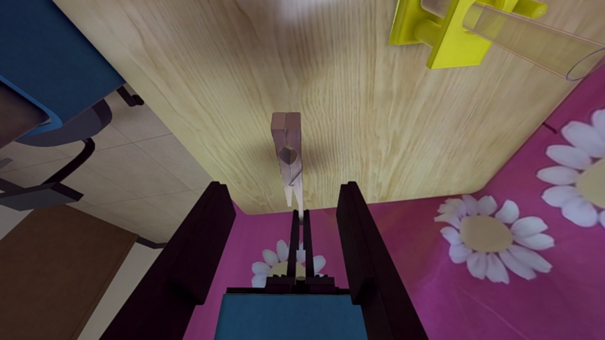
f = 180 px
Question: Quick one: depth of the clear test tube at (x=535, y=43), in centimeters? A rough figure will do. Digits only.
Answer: 9

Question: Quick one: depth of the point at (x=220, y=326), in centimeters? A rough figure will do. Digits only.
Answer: 15

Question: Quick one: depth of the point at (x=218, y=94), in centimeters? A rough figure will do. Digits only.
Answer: 26

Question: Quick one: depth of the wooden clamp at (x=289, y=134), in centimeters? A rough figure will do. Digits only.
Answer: 10

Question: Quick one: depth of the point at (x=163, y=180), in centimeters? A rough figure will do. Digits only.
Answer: 162

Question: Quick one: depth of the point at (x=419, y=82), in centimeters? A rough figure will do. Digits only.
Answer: 24

